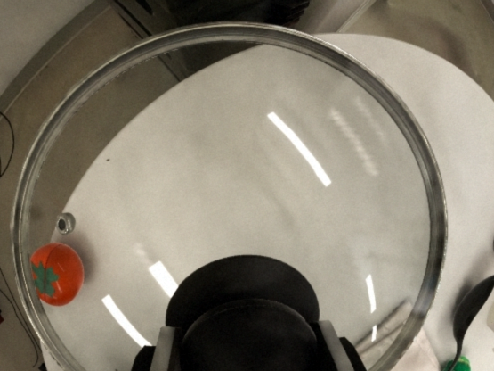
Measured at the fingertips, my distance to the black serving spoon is 33.4 cm.
